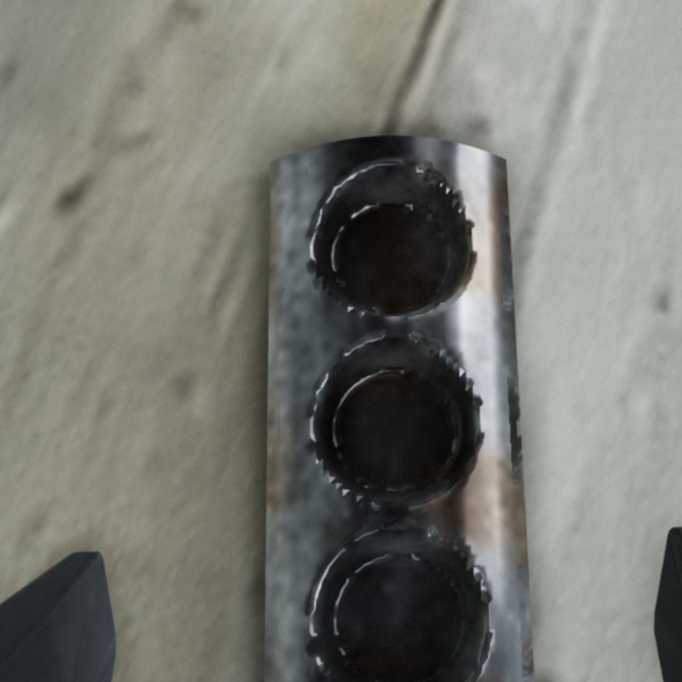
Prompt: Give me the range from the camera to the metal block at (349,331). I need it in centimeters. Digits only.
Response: 12.5

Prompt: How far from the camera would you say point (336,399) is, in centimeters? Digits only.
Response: 12.9

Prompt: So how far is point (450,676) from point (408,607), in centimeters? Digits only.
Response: 0.9

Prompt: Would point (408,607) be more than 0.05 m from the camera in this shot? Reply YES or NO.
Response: YES.

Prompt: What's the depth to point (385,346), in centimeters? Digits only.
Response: 12.6

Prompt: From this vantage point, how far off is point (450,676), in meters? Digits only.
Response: 0.118

